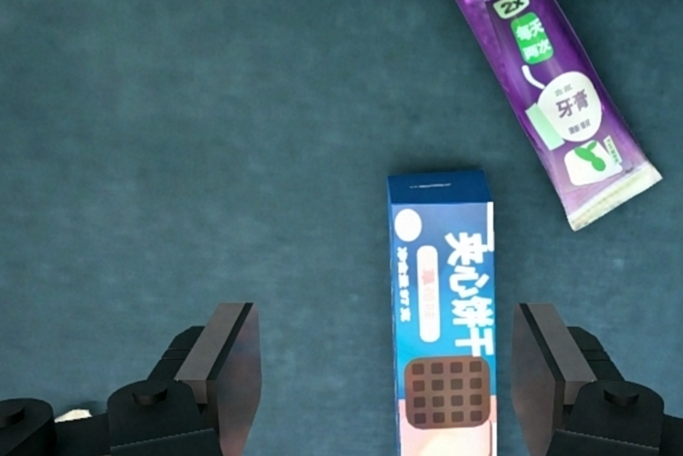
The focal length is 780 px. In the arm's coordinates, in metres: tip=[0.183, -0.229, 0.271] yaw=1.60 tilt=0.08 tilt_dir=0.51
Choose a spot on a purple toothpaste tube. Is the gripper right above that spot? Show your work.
Purple toothpaste tube: pixel (543, 65)
Where the gripper would land: (367, 105)
Gap right in the picture ≈ 0.080 m
Gap up in the picture ≈ 0.024 m
Picture right, in the arm's axes = (cos(yaw), sin(yaw)) = (cos(1.60), sin(1.60)) = (-0.029, 1.000)
Picture up, in the arm's axes = (-sin(yaw), cos(yaw)) = (-1.000, -0.029)
Move = gap right · picture right + gap up · picture up = 0.080 · (-0.029, 1.000) + 0.024 · (-1.000, -0.029) = (-0.026, 0.079) m
New position = tip + move = (0.183, -0.229) + (-0.026, 0.079) = (0.157, -0.150) m
Length of the move = √((-0.026)² + 0.079²) = 0.083 m
Lined up (within 0.02 m)? 0.083 ≥ 0.02, so no
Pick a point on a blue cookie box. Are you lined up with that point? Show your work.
Blue cookie box: pixel (463, 325)
Where the gripper would land: (367, 105)
Gap right in the picture ≈ 0.045 m
Gap up in the picture ≈ -0.099 m
Picture right, in the arm's axes = (cos(yaw), sin(yaw)) = (cos(1.60), sin(1.60)) = (-0.029, 1.000)
Picture up, in the arm's axes = (-sin(yaw), cos(yaw)) = (-1.000, -0.029)
Move = gap right · picture right + gap up · picture up = 0.045 · (-0.029, 1.000) + (-0.099) · (-1.000, -0.029) = (0.098, 0.048) m
New position = tip + move = (0.183, -0.229) + (0.098, 0.048) = (0.281, -0.181) m
Length of the move = √(0.098² + 0.048²) = 0.109 m
Lined up (within 0.02 m)? 0.109 ≥ 0.02, so no
